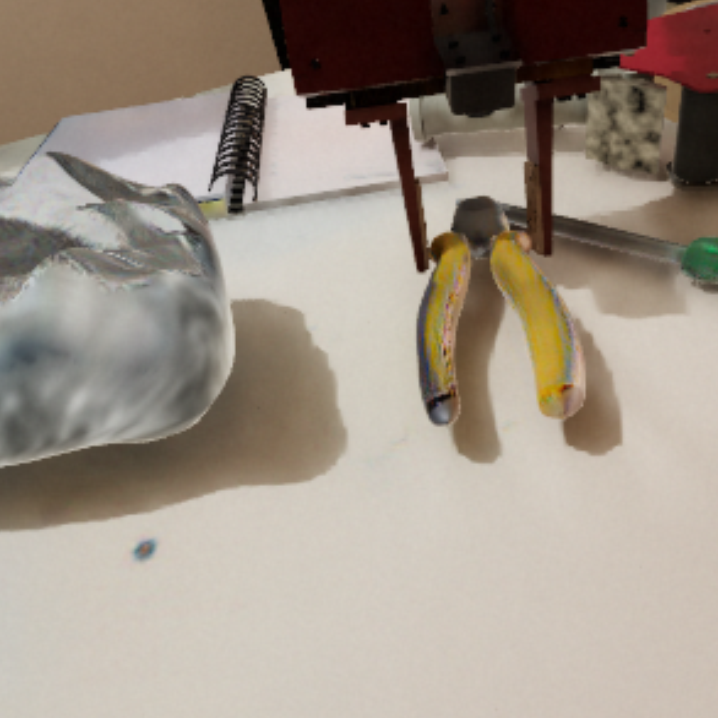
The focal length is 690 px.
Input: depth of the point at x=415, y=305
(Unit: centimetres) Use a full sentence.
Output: Seen from the camera, the point at x=415, y=305 lies at a depth of 31.9 centimetres.
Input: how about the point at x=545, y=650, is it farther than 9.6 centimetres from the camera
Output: yes
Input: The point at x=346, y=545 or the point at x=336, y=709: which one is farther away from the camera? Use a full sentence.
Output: In this photo, of the point at x=346, y=545 and the point at x=336, y=709, the more distant one is the point at x=346, y=545.
